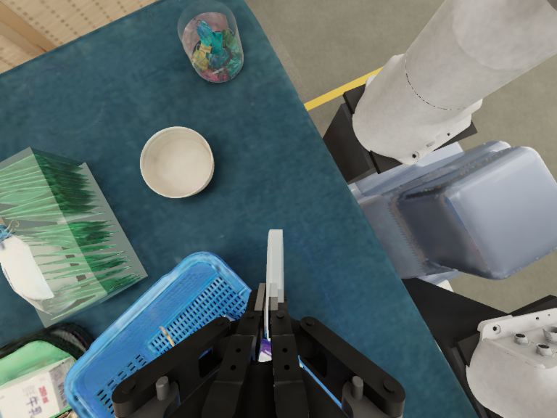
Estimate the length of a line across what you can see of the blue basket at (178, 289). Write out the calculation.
Real size ≈ 27.2 cm
Edges: (68, 403), (233, 271)
Apparent size = sqrt((233 - 68)^2 + (403 - 271)^2) = 211 px
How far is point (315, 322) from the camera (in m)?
0.128
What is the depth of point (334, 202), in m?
0.396
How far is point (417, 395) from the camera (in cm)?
37.4
